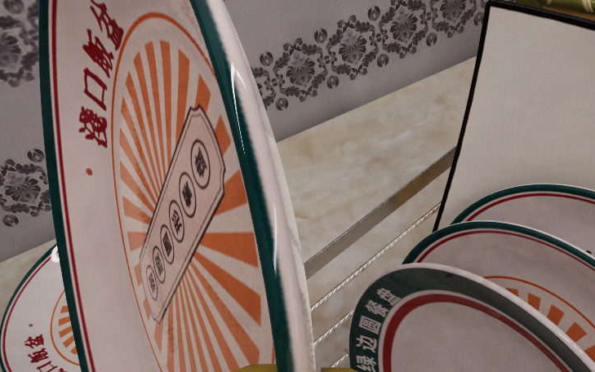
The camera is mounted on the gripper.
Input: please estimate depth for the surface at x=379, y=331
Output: 12.3 inches
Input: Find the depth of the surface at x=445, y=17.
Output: 23.3 inches
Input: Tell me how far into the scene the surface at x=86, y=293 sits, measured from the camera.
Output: 9.1 inches
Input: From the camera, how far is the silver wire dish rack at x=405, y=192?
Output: 14.4 inches
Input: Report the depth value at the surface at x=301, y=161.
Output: 22.8 inches
